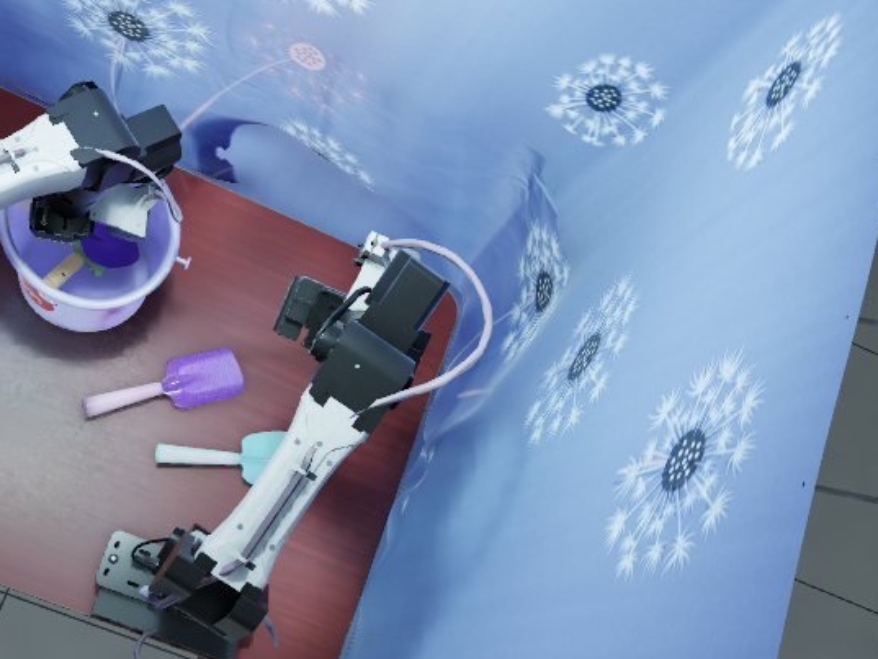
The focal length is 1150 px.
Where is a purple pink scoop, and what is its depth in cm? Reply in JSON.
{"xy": [203, 385], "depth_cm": 148.0}
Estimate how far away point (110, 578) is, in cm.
138.4
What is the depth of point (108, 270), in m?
1.49
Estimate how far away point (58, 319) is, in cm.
142.2
